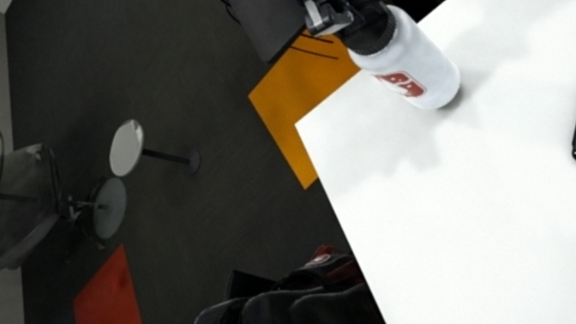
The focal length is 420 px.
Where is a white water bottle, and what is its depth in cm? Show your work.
Position in the image: (394, 68)
Edges: (388, 87), (431, 39)
Span in pixels = √((431 - 388)² + (87 - 39)²) = 64 px
Actual span ≈ 8.7 cm
Depth = focal length × actual span / span in pixels = 420 × 8.7 / 64 = 57.1 cm
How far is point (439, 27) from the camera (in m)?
0.76
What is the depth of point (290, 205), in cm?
178.3
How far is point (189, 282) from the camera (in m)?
2.06
